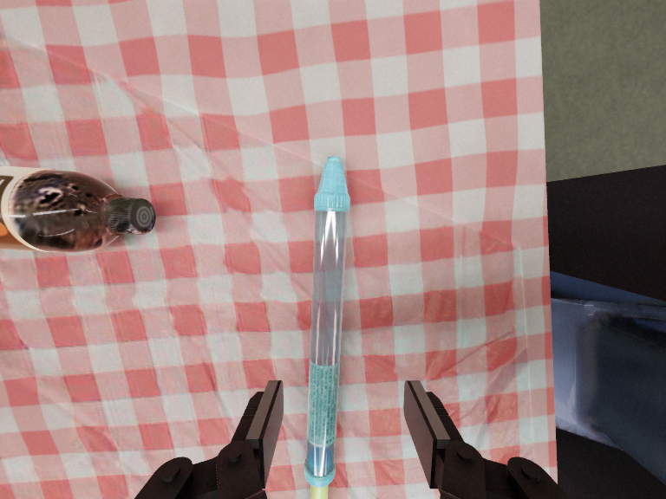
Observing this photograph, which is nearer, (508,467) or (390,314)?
(508,467)

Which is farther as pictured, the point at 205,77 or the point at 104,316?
the point at 104,316

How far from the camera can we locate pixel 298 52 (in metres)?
0.219

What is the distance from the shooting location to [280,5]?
0.704 ft

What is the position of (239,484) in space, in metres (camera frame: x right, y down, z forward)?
(-0.029, 0.073, 0.080)

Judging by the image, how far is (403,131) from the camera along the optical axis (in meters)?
0.228

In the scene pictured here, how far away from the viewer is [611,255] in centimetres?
31.4

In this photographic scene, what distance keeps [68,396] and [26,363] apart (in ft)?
0.174

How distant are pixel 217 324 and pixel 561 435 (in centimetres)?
69.3

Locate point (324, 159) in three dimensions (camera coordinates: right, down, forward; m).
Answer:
(-0.007, -0.081, 0.232)

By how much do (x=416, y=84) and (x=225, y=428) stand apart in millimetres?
384

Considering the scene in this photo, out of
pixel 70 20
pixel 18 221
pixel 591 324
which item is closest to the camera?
pixel 18 221

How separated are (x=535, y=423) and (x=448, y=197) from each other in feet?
0.832

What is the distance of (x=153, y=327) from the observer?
0.255m

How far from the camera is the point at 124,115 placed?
22.7 centimetres

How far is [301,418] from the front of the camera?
0.268 meters

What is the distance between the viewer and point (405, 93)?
223 millimetres

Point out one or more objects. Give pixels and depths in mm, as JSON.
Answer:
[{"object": "brown drink bottle", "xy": [75, 227], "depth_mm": 184}, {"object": "water blaster", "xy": [326, 259], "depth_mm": 212}]
